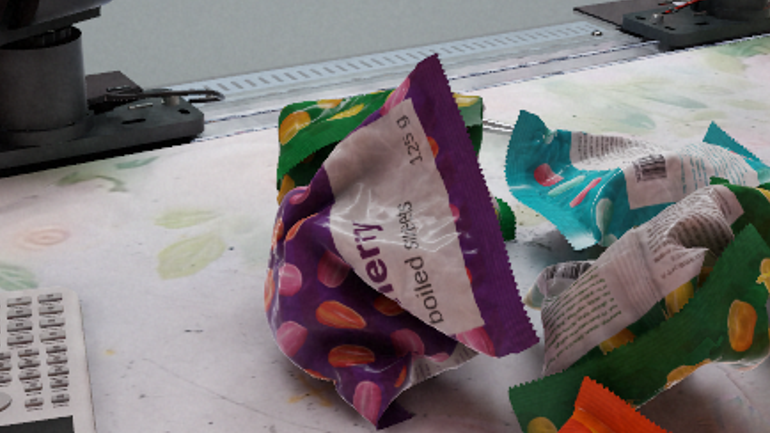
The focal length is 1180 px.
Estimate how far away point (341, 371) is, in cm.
47.8
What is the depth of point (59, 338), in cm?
50.4
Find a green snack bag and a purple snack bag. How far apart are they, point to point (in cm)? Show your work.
Green snack bag: pixel (708, 245), depth ≈ 45.6 cm
Purple snack bag: pixel (398, 299), depth ≈ 46.4 cm
Difference in the image plane ≈ 12.2 cm
Depth difference = 46.4 − 45.6 = 0.8 cm
Total distance = √(difference in the image plane² + depth difference²) = √(12.2² + 0.8²) = 12.2 cm
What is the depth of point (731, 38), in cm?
101.3
